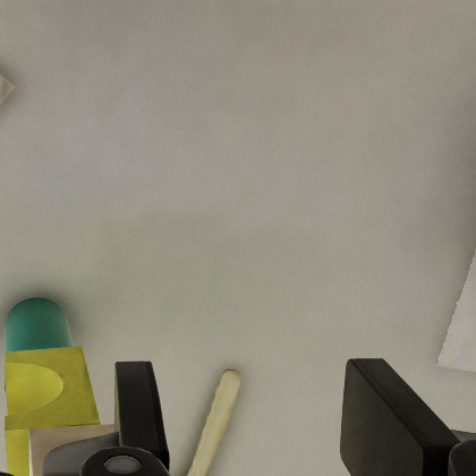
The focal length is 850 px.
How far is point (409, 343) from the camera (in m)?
0.405
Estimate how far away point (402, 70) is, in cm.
36.7
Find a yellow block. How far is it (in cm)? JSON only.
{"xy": [49, 380], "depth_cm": 30.0}
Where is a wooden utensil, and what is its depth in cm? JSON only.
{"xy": [207, 435], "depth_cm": 39.9}
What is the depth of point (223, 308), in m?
0.387
